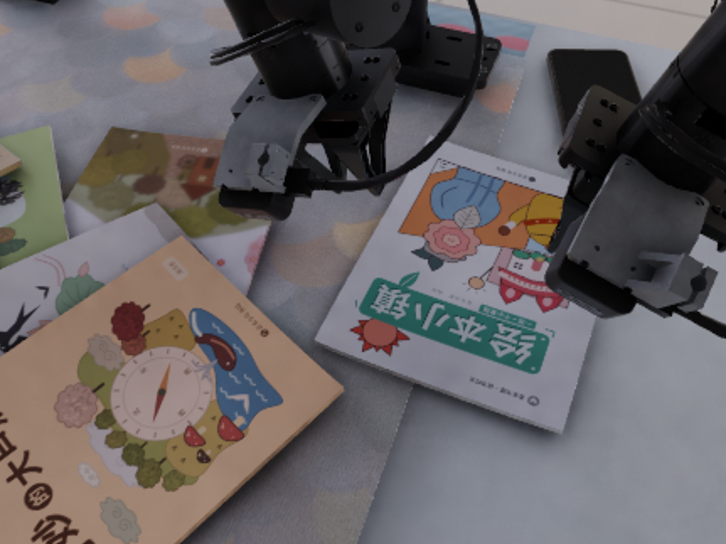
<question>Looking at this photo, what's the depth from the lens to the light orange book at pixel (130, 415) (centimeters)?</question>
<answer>47.6 centimeters.</answer>
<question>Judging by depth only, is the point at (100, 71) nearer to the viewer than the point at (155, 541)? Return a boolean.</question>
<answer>False</answer>
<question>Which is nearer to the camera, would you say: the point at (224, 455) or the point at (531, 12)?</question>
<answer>The point at (224, 455).</answer>
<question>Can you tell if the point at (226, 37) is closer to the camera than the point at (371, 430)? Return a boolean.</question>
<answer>False</answer>
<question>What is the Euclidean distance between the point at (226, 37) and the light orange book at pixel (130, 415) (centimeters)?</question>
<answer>42.4 centimeters.</answer>
